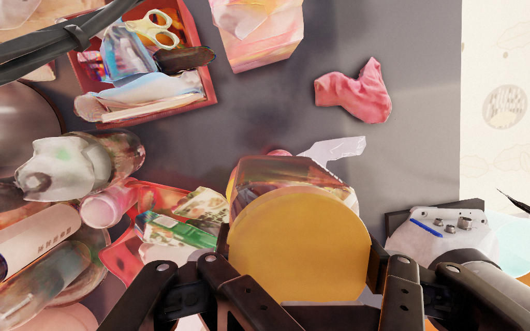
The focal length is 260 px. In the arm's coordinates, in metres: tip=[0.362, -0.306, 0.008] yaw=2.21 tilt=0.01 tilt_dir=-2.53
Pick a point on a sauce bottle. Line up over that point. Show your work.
Sauce bottle: pixel (20, 240)
Where the gripper would land: (286, 223)
Error right in the picture ≈ -0.349 m
Error up in the picture ≈ -0.121 m
Picture right, in the arm's axes = (cos(yaw), sin(yaw)) = (cos(2.21), sin(2.21)) = (-0.597, 0.803)
Picture up, in the arm's axes = (-sin(yaw), cos(yaw)) = (-0.803, -0.597)
Move = error right · picture right + error up · picture up = -0.349 · (-0.597, 0.803) + (-0.121) · (-0.803, -0.597) = (0.306, -0.208) m
New position = tip + move = (0.362, -0.306) + (0.306, -0.208) = (0.668, -0.514) m
Distance to move = √(0.306² + (-0.208)²) = 0.370 m
Lined up already (within 0.02 m)? 0.370 ≥ 0.02, so no
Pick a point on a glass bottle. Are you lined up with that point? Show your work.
Glass bottle: pixel (37, 291)
Where the gripper would land: (286, 223)
Error right in the picture ≈ -0.340 m
Error up in the picture ≈ -0.208 m
Picture right, in the arm's axes = (cos(yaw), sin(yaw)) = (cos(2.21), sin(2.21)) = (-0.597, 0.803)
Picture up, in the arm's axes = (-sin(yaw), cos(yaw)) = (-0.803, -0.597)
Move = error right · picture right + error up · picture up = -0.340 · (-0.597, 0.803) + (-0.208) · (-0.803, -0.597) = (0.370, -0.149) m
New position = tip + move = (0.362, -0.306) + (0.370, -0.149) = (0.732, -0.455) m
Distance to move = √(0.370² + (-0.149)²) = 0.399 m
Lined up (within 0.02 m)? 0.399 ≥ 0.02, so no
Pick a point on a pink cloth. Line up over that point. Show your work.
Pink cloth: pixel (377, 107)
Where the gripper would land: (286, 223)
Error right in the picture ≈ 0.197 m
Error up in the picture ≈ 0.096 m
Picture right, in the arm's axes = (cos(yaw), sin(yaw)) = (cos(2.21), sin(2.21)) = (-0.597, 0.803)
Picture up, in the arm's axes = (-sin(yaw), cos(yaw)) = (-0.803, -0.597)
Move = error right · picture right + error up · picture up = 0.197 · (-0.597, 0.803) + 0.096 · (-0.803, -0.597) = (-0.195, 0.101) m
New position = tip + move = (0.362, -0.306) + (-0.195, 0.101) = (0.167, -0.205) m
Distance to move = √((-0.195)² + 0.101²) = 0.220 m
Lined up already (within 0.02 m)? 0.220 ≥ 0.02, so no
